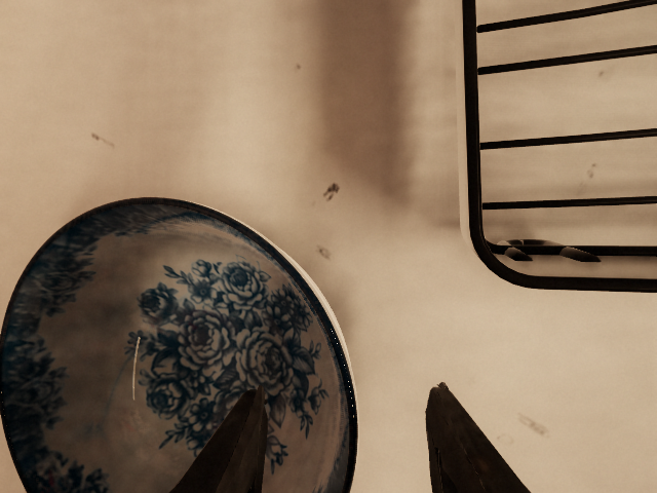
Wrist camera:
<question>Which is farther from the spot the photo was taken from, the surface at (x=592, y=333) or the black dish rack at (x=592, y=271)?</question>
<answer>the surface at (x=592, y=333)</answer>
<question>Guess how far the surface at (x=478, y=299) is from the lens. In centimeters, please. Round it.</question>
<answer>14 cm</answer>
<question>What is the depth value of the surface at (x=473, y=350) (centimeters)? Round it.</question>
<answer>14 cm</answer>
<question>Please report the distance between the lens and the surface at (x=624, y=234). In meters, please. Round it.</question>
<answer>0.13 m</answer>
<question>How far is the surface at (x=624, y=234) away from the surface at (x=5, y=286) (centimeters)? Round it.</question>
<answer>27 cm</answer>
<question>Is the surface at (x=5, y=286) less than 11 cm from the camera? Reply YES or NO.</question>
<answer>NO</answer>
